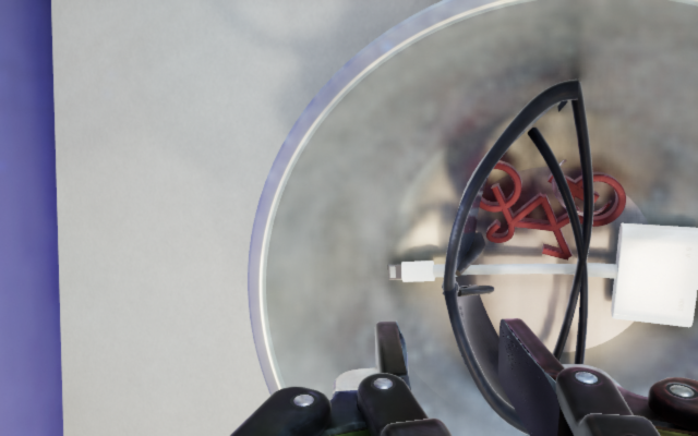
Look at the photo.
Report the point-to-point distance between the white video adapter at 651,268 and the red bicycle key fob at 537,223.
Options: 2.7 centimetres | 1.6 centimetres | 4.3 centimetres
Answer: 4.3 centimetres
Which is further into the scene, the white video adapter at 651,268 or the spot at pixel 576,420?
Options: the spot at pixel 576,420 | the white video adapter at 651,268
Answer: the white video adapter at 651,268
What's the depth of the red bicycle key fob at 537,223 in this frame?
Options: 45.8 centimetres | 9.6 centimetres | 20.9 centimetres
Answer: 20.9 centimetres
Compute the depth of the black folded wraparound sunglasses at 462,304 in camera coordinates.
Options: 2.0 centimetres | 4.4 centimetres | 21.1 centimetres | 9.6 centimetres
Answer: 21.1 centimetres
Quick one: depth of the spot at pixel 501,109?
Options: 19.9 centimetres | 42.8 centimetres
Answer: 19.9 centimetres
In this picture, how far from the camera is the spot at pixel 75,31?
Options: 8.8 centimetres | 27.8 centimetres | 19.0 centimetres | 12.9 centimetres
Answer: 27.8 centimetres
